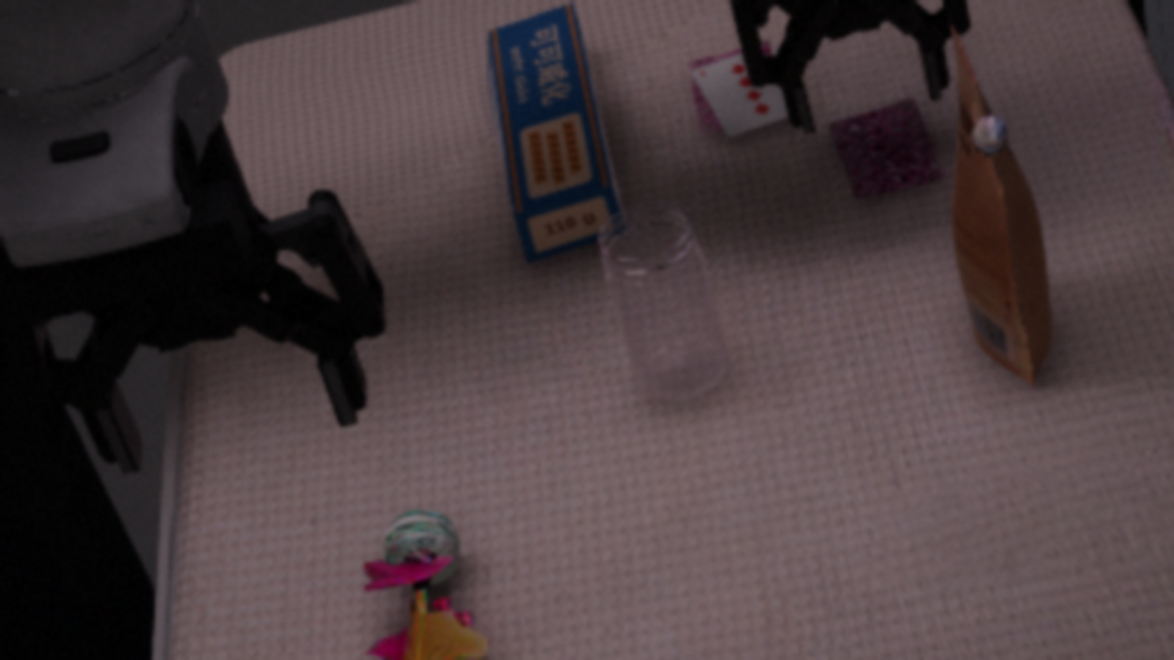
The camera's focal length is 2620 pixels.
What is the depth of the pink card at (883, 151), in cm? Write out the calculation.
True span ≈ 5.7 cm
Edge pixels: (842, 165), (929, 136)
Span in the image = sqrt((929 - 842)^2 + (165 - 136)^2) = 92 px
Depth = focal length * true span / span in the image = 2620 * 5.7 / 92 = 162.3 cm
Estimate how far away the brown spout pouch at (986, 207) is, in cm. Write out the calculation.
True span ≈ 4.5 cm
Edge pixels: (951, 214), (1034, 200)
Span in the image = sqrt((1034 - 951)^2 + (214 - 200)^2) = 84 px
Depth = focal length * true span / span in the image = 2620 * 4.5 / 84 = 140.4 cm
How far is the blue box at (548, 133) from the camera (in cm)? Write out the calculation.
True span ≈ 7.3 cm
Edge pixels: (497, 145), (602, 121)
Span in the image = sqrt((602 - 497)^2 + (145 - 121)^2) = 108 px
Depth = focal length * true span / span in the image = 2620 * 7.3 / 108 = 177.1 cm
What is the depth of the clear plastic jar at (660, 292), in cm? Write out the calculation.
True span ≈ 11.5 cm
Edge pixels: (637, 204), (688, 398)
Span in the image = sqrt((688 - 637)^2 + (398 - 204)^2) = 201 px
Depth = focal length * true span / span in the image = 2620 * 11.5 / 201 = 149.9 cm
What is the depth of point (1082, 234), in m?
1.55
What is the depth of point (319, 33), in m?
1.89
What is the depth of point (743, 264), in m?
1.59
